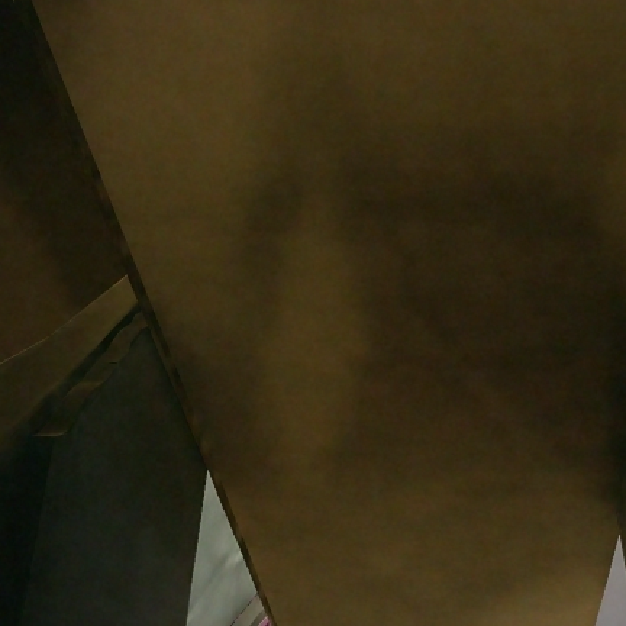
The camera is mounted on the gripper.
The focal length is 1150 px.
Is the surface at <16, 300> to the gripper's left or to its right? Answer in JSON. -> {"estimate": "left"}
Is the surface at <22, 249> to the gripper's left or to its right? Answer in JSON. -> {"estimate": "left"}
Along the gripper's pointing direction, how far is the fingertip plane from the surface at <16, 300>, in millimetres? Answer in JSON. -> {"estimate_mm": 7}
